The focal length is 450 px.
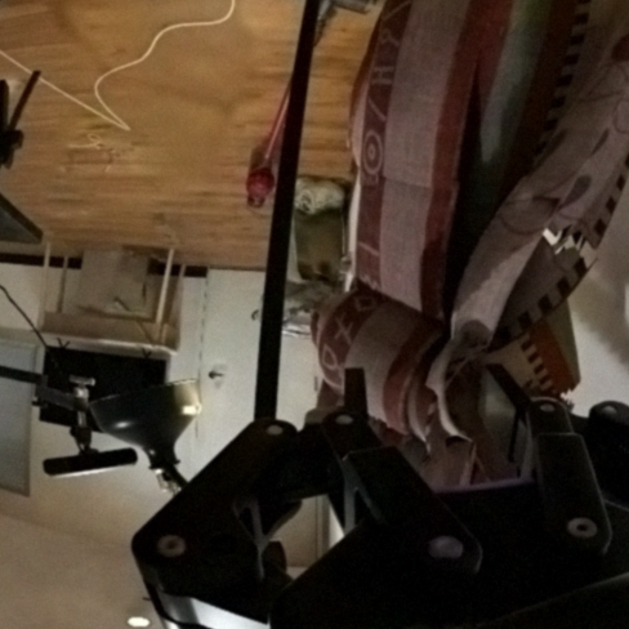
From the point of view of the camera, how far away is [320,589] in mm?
68

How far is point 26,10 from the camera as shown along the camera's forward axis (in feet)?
3.38

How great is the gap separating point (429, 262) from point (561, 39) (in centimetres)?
10.3

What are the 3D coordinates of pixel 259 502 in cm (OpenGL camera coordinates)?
(-1.6, -5.3, -11.9)

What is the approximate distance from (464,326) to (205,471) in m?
0.10

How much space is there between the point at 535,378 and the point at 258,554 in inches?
7.04

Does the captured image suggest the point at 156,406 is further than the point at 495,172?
Yes

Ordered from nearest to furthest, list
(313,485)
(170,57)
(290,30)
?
(313,485), (290,30), (170,57)

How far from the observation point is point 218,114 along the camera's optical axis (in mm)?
1649

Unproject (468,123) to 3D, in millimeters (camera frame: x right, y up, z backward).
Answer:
(61, 75, -160)

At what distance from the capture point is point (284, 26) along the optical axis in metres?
1.18

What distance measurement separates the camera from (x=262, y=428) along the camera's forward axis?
117 millimetres

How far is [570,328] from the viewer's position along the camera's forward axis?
0.20 metres

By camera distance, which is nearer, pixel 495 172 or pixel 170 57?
pixel 495 172

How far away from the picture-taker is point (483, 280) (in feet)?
0.47

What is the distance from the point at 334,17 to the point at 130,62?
749mm

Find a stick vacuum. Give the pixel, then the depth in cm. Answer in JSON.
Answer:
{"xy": [259, 159], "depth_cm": 179.5}

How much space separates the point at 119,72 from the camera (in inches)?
54.48
